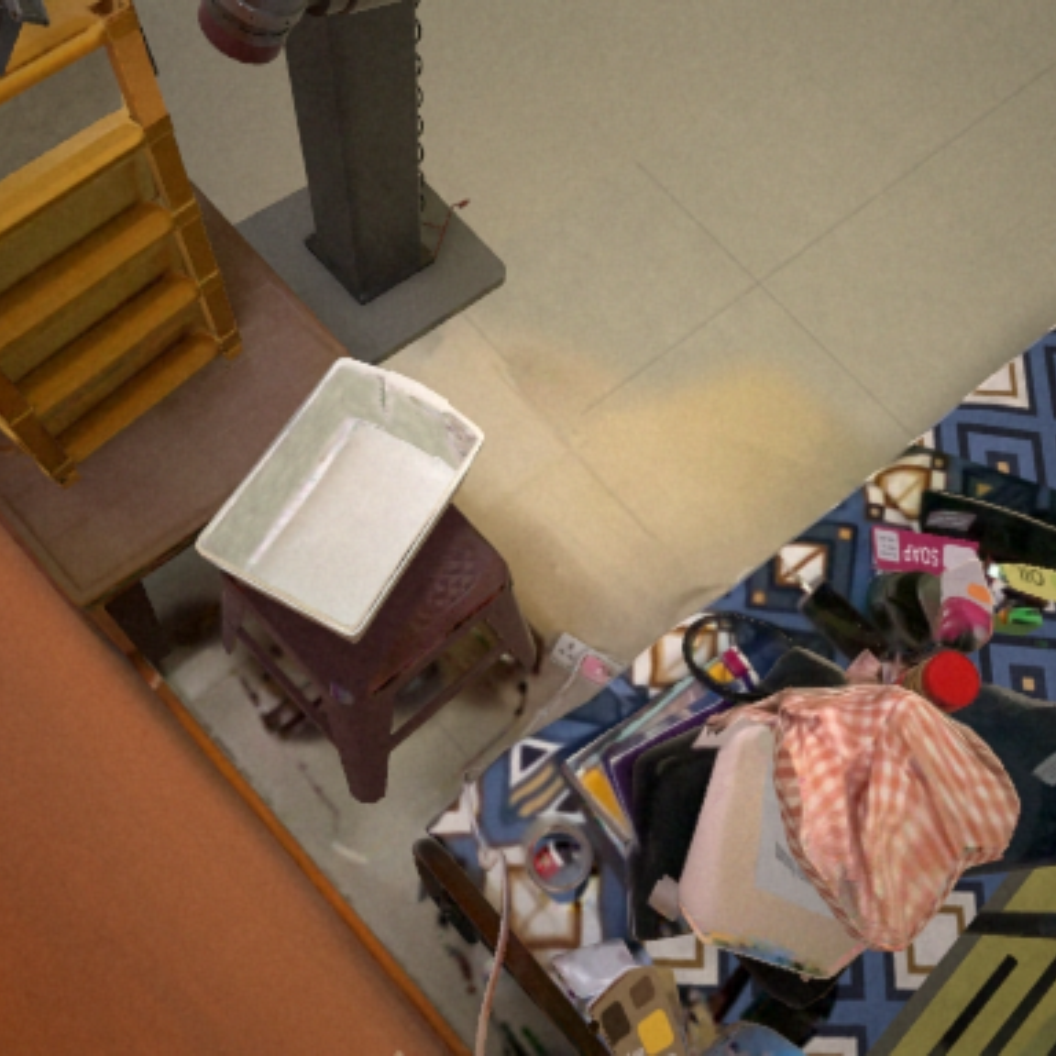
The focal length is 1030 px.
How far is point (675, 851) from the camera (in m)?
1.40
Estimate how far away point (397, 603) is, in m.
1.48
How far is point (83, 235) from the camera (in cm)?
124.9
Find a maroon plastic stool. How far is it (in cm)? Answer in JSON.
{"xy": [358, 716], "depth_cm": 147.5}
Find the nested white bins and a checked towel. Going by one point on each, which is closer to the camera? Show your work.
Nested white bins: at (320, 496), depth: about 149.2 cm
Checked towel: at (900, 779), depth: about 128.1 cm
Depths: 128.1 < 149.2
Answer: checked towel
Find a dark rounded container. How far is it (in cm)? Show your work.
Location: (892, 603)
Edge pixels: (878, 629), (933, 575)
Span in pixels = sqrt((933 - 878)^2 + (629 - 575)^2) = 77 px
True span: about 13.0 cm
Depth = focal length * true span / span in pixels = 1030 * 13.0 / 77 = 173.9 cm
